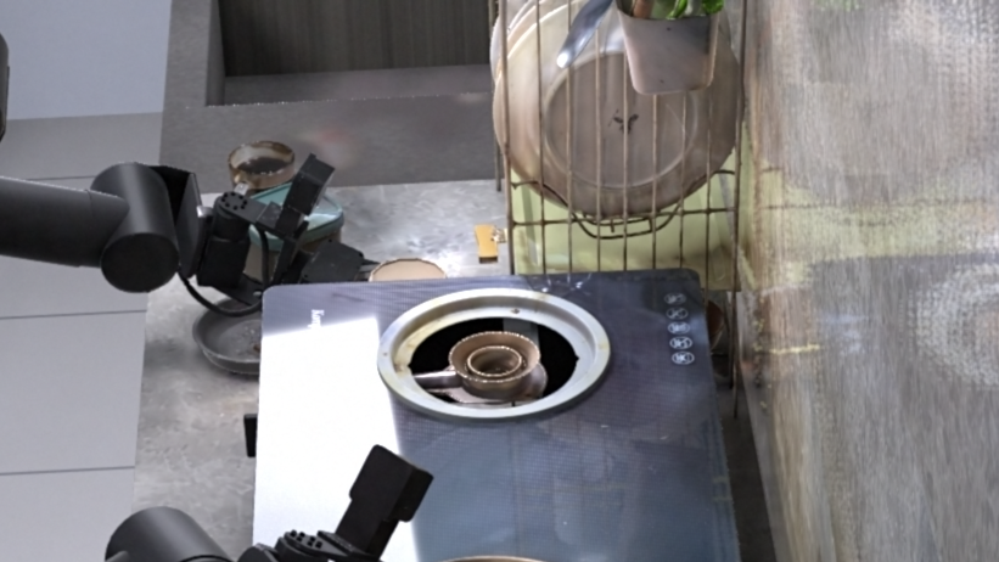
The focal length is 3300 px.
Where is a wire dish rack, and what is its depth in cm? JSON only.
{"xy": [487, 241], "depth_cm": 321.0}
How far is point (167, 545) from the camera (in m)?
2.330
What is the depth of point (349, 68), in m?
4.111
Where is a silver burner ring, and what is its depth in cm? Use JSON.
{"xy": [591, 347], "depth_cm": 300.9}
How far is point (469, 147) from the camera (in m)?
3.638
